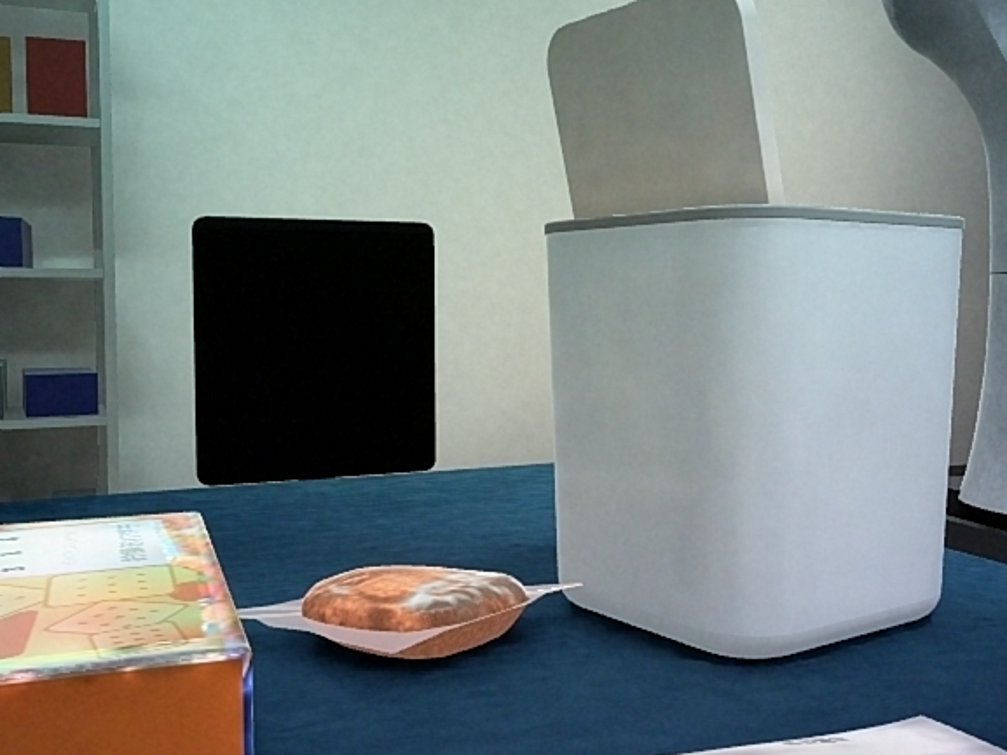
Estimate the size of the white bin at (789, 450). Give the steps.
Real span ≈ 23.1 cm
Edge pixels: (750, 658), (757, 10)
Apparent span = √((757 − 750)² + (658 − 10)²) = 648 px
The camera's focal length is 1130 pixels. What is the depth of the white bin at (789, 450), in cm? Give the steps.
Distance = focal length × real span ÷ apparent span = 1130 × 23.1 ÷ 648 = 40.3 cm
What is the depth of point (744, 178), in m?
0.409
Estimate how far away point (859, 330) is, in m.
0.419
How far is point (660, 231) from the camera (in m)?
0.420
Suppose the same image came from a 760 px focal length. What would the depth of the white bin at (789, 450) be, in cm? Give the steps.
Distance = focal length × real span ÷ apparent span = 760 × 23.1 ÷ 648 = 27.1 cm
